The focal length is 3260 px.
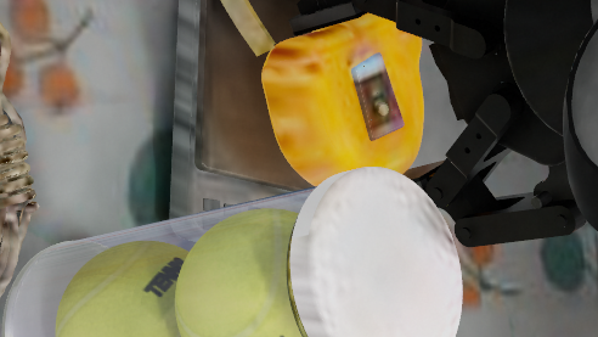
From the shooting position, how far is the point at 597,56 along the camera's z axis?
101.9cm

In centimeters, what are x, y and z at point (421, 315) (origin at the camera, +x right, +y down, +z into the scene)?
(4.2, 5.1, 113.2)

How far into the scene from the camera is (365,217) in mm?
1121

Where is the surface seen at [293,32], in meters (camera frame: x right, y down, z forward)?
(-0.002, -0.054, 1.288)

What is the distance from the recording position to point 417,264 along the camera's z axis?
113.6 cm

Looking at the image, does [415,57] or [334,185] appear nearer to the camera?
[334,185]

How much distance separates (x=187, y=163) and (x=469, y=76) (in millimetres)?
121

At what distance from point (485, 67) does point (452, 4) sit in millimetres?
27

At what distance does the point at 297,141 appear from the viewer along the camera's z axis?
4.162 ft

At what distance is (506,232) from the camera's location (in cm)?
125.4

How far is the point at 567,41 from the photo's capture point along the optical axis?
117.1 centimetres

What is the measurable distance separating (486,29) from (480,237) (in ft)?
0.293

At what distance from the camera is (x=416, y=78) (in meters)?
1.299

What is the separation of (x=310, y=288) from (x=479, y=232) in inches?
6.98

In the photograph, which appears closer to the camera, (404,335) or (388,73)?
(404,335)

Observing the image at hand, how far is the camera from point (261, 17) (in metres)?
1.313
